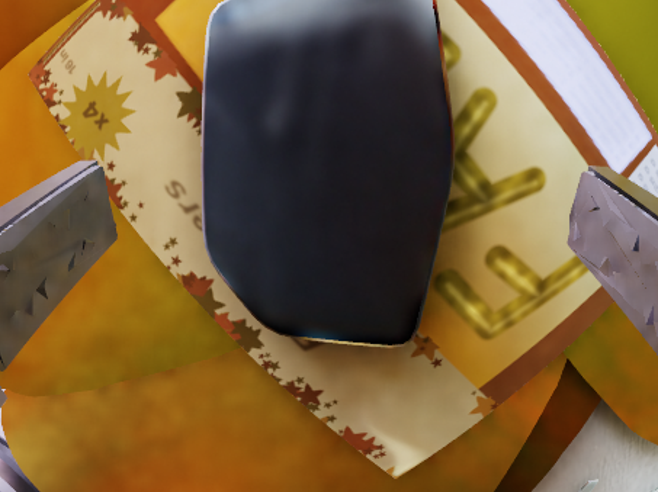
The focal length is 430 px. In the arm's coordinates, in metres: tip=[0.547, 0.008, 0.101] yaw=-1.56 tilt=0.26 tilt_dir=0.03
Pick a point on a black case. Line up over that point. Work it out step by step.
Black case: pixel (278, 111)
Where the gripper would land: (344, 182)
Gap right in the image ~ -0.018 m
Gap up in the image ~ 0.019 m
Image right, in the arm's axes = (cos(yaw), sin(yaw)) = (cos(-1.56), sin(-1.56)) = (0.011, -1.000)
Image up, in the arm's axes = (-sin(yaw), cos(yaw)) = (1.000, 0.011)
Move = gap right * image right + gap up * image up = -0.018 * (0.011, -1.000) + 0.019 * (1.000, 0.011) = (0.019, 0.018) m
Target = tip + move = (0.547, 0.008) + (0.019, 0.018) = (0.566, 0.026) m
Distance to move = sqrt(0.019**2 + 0.018**2) = 0.026 m
Lined up before moving (within 0.02 m)? 0.026 >= 0.02, so no
